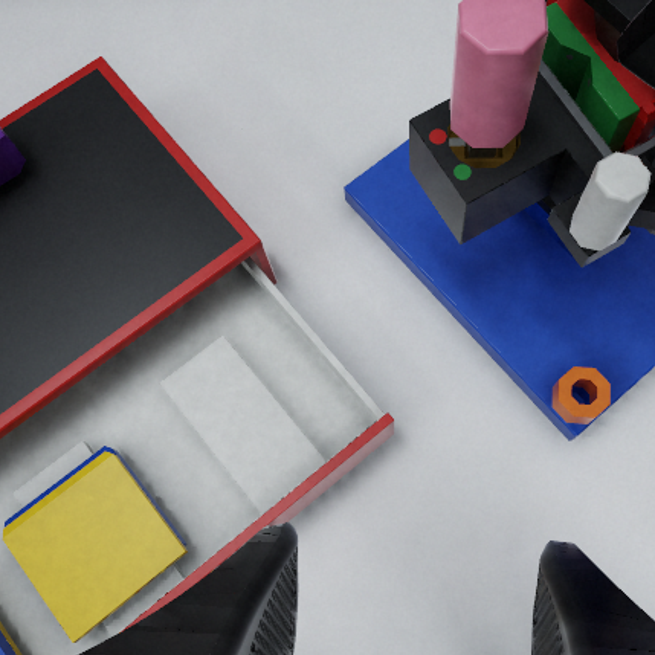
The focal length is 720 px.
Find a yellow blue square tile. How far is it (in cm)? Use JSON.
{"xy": [57, 542], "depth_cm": 26.2}
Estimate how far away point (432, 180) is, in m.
0.222
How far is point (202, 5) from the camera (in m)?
0.357
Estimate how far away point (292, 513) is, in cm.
27.4
